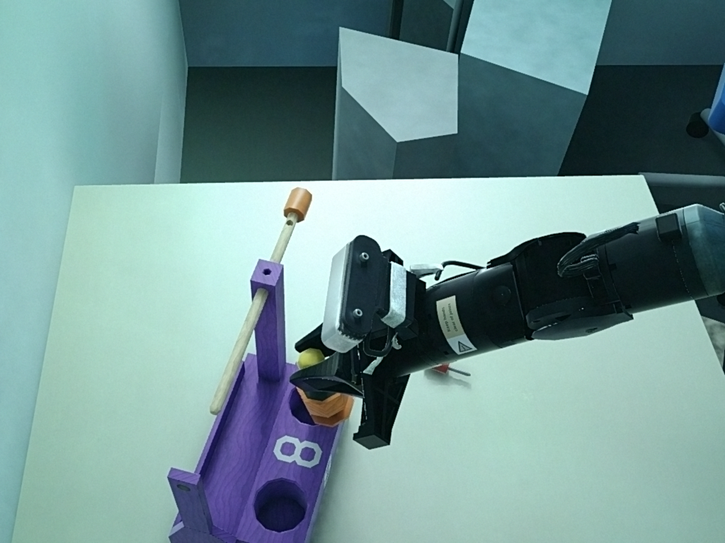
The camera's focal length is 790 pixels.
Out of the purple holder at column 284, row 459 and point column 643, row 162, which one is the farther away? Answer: point column 643, row 162
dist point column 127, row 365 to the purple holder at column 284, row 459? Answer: around 21.2 centimeters
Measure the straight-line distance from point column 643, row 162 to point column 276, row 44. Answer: around 104.2 centimeters
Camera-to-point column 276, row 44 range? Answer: around 218.3 centimeters
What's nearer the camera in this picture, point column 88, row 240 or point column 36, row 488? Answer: point column 36, row 488
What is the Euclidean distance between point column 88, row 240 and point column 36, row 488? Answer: around 28.9 centimeters
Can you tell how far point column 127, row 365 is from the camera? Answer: around 79.8 centimeters
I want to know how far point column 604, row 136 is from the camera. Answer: around 215.4 centimeters
